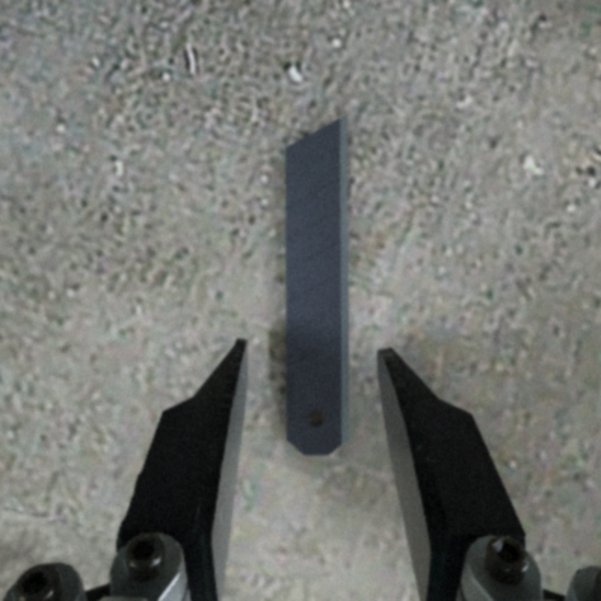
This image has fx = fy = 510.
The grey cutter blade: how wide? (Unit: inches) Answer: 0.7 inches or so.
how long the grey cutter blade in real life
(Unit: inches) Answer: It measures roughly 3.7 inches.
How far is the grey cutter blade from me, looking through this camera? (Unit: inches) Answer: Its depth is about 5.8 inches.
